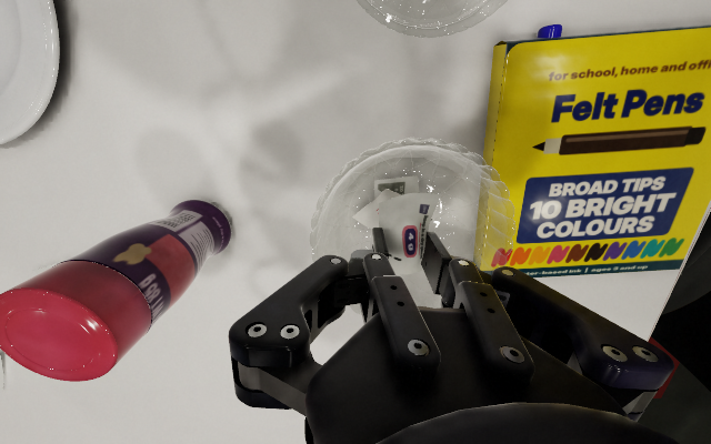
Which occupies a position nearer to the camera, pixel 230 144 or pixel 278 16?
pixel 278 16

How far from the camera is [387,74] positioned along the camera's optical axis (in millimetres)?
183

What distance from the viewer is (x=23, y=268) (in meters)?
0.238

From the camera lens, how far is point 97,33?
174mm

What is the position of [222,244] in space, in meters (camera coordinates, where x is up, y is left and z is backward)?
(-0.018, 0.104, -0.213)

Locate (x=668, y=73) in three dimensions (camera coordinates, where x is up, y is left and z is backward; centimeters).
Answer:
(9.0, -19.0, -16.6)

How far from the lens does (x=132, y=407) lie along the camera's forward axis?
0.305m

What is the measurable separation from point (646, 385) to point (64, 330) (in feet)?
0.663

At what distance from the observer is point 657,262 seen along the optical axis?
0.216 metres

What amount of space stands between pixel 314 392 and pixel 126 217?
236 mm

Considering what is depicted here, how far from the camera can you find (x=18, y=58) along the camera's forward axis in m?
0.176

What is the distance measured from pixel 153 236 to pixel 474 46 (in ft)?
0.741

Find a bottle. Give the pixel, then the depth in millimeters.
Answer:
(204,226), 193 millimeters

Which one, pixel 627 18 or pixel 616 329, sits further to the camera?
pixel 627 18

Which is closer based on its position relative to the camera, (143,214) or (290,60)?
(290,60)

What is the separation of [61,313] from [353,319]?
19.8 cm

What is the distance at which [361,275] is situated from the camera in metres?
0.123

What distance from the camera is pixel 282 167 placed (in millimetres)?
205
